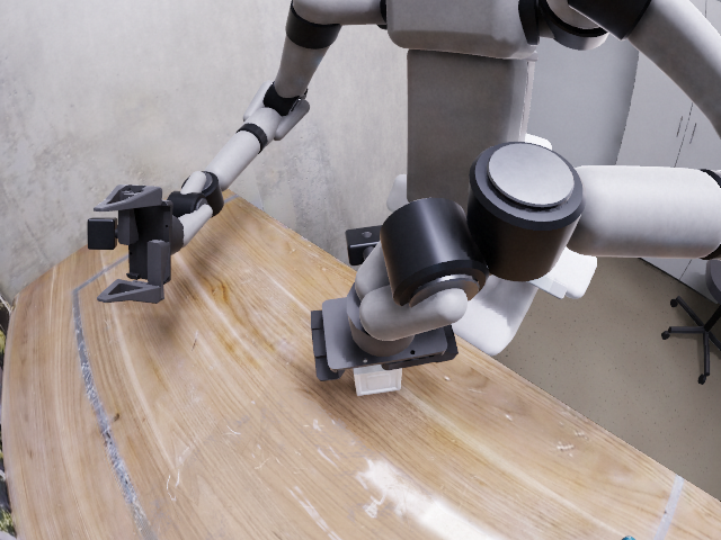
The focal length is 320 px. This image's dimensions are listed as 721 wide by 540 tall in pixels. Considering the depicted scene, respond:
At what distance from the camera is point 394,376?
349 mm

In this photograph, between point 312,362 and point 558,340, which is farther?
point 558,340

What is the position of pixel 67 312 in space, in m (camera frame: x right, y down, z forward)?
(-0.638, 0.092, 0.493)

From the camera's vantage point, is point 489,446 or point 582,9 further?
point 489,446

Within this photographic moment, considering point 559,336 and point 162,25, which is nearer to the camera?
point 162,25

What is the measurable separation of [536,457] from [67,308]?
0.882 meters

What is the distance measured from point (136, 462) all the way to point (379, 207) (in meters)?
1.501

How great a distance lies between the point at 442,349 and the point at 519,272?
4.65 inches

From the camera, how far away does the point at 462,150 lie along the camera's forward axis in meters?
0.425

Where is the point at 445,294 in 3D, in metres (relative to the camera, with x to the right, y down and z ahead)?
(0.045, 0.013, 0.167)

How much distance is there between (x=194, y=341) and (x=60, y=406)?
0.286m

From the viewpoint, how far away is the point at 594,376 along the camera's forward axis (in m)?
1.186

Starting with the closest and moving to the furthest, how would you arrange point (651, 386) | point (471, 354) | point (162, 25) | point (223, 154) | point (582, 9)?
1. point (582, 9)
2. point (471, 354)
3. point (223, 154)
4. point (162, 25)
5. point (651, 386)

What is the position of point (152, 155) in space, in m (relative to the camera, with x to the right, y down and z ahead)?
(-0.597, -0.329, 0.755)

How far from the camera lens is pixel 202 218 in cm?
41.4

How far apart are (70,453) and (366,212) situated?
1.478 metres

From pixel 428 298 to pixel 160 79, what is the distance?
3.080 feet

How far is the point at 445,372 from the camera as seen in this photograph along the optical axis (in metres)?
0.383

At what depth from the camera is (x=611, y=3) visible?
13.4 cm

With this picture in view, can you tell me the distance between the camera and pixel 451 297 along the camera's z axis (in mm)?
166

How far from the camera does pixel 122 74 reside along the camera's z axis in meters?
0.576

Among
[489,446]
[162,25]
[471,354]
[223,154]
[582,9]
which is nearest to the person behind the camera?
[582,9]

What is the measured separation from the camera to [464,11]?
275 millimetres
